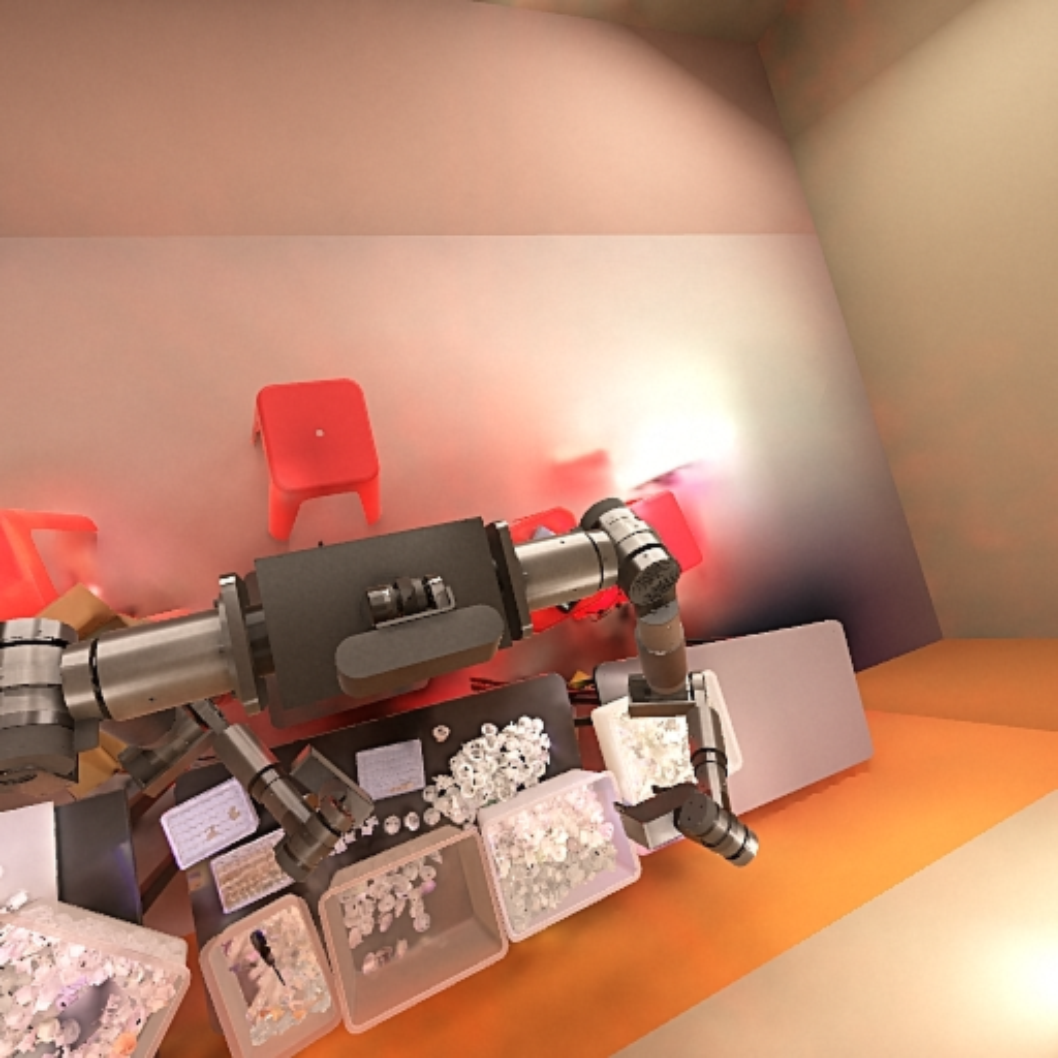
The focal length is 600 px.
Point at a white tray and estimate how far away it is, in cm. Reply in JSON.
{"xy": [381, 775], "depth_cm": 120.9}
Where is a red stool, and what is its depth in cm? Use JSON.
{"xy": [339, 455], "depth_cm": 157.7}
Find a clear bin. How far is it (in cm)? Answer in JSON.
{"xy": [71, 959], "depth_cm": 91.2}
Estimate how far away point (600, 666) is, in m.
1.418
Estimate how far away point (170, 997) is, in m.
0.935
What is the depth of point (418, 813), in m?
1.222
